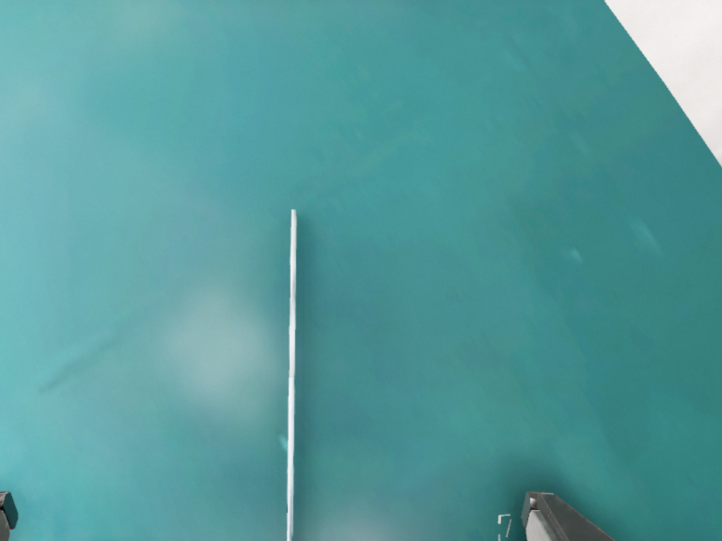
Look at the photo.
[INFO] the thin silver solder wire at x=291, y=293 depth: 109 millimetres.
[INFO] camera range to pixel x=705, y=450: 108 millimetres.
[INFO] pixel x=683, y=255 z-depth: 115 millimetres.
